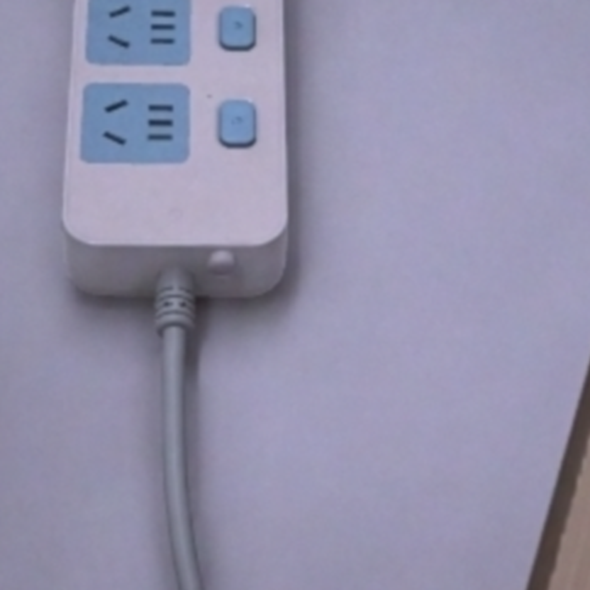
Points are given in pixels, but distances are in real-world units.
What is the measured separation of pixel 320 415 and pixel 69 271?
0.09m

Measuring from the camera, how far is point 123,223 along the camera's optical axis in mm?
667

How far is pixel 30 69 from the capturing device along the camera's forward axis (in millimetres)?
742

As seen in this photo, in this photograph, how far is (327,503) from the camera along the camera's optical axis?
644mm

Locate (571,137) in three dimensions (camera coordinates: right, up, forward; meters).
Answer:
(0.094, 0.053, 0.733)

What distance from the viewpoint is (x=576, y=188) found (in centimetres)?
72.0

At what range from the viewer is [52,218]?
0.70 metres

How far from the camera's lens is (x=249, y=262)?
2.196ft

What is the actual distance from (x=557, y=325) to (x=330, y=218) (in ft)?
0.27

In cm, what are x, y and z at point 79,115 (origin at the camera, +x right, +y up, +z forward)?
(-6.8, 5.7, 69.2)

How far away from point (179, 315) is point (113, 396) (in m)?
0.03

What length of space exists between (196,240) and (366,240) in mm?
66

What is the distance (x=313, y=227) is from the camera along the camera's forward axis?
0.71 m

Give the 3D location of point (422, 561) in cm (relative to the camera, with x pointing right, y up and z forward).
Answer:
(3.7, -7.7, 63.3)

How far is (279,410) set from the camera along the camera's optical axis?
663 mm

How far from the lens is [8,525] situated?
636 millimetres

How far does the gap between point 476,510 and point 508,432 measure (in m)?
0.03
